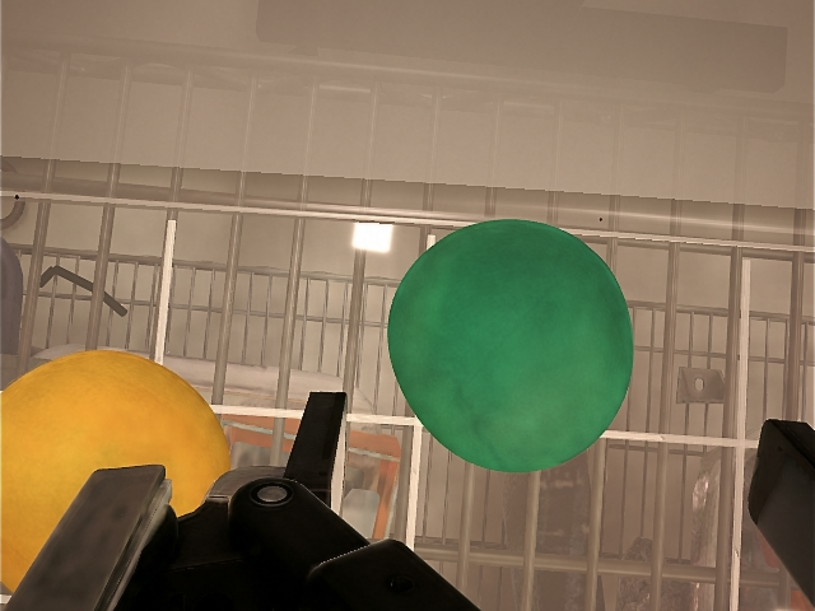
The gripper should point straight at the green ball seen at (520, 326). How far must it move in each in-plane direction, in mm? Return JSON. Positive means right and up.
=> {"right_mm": -2, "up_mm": 11}
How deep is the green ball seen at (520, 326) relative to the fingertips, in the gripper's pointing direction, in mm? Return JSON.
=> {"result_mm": 28}
